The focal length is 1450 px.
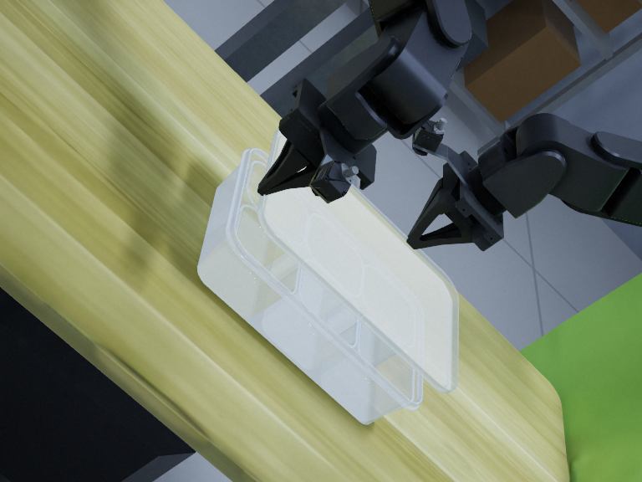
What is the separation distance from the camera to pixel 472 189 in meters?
1.499

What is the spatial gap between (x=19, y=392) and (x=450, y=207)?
78.1cm

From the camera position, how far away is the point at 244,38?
2.000m

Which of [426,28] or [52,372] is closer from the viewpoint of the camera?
[426,28]

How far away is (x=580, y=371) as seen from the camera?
197.4 cm

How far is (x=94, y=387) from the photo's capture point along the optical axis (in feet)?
6.641

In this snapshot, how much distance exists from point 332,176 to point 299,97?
0.102 meters

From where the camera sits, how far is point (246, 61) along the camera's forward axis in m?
1.996

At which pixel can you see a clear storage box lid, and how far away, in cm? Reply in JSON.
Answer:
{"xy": [372, 284], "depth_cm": 144.8}

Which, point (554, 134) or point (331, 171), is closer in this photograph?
point (331, 171)

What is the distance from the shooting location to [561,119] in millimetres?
1501

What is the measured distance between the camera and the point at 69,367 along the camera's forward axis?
2007 millimetres

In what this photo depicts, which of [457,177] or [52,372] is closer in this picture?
[457,177]

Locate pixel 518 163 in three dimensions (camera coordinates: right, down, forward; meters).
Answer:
(0.199, -0.078, 1.463)

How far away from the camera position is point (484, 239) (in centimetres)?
150.2

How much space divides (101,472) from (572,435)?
67.3 centimetres

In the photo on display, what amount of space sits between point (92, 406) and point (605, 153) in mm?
873

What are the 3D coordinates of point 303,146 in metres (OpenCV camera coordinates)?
(-0.016, -0.085, 1.312)
